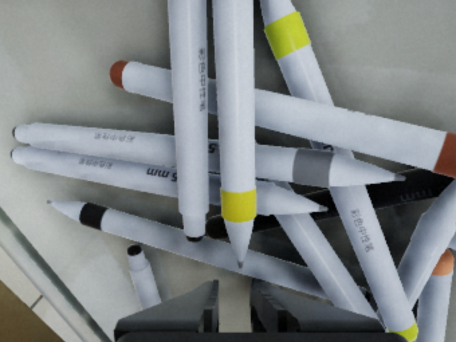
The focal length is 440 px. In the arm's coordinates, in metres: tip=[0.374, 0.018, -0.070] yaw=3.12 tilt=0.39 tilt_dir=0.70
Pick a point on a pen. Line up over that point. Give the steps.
Pen: at (148, 294)
Where the gripper would land: (237, 284)
Gap right in the picture: about -0.040 m
Gap up in the picture: about -0.009 m
Picture right, in the arm's axes = (cos(yaw), sin(yaw)) = (cos(3.12), sin(3.12)) = (-1.000, 0.022)
Picture up, in the arm's axes = (-sin(yaw), cos(yaw)) = (-0.022, -1.000)
Move = gap right * picture right + gap up * picture up = -0.040 * (-1.000, 0.022) + (-0.009) * (-0.022, -1.000) = (0.040, 0.008) m
Goal = tip + move = (0.374, 0.018) + (0.040, 0.008) = (0.414, 0.026) m
Length of the move = sqrt(0.040^2 + 0.008^2) = 0.041 m
Lined up to begin with (within 0.02 m)? 0.041 >= 0.02, so no
